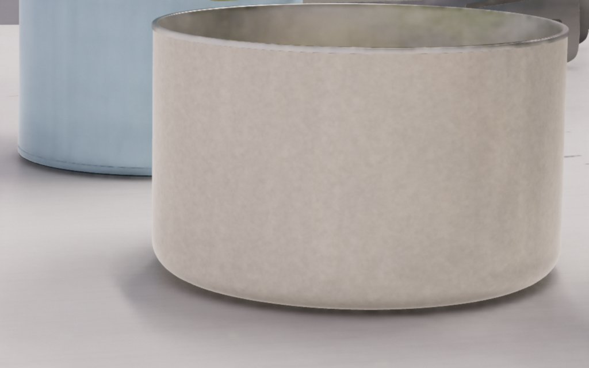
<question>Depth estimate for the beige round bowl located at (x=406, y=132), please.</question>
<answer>48.2 centimetres</answer>
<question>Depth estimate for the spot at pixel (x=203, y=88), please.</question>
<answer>49.6 centimetres</answer>
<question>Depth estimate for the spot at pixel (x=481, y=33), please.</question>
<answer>57.3 centimetres</answer>
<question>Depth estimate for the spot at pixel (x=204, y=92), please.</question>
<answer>49.6 centimetres</answer>
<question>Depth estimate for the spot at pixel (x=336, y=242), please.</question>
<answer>48.6 centimetres</answer>
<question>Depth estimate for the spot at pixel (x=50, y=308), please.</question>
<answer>49.4 centimetres</answer>
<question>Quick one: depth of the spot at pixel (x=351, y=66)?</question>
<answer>47.8 centimetres</answer>
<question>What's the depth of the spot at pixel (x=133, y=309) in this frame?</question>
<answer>49.5 centimetres</answer>
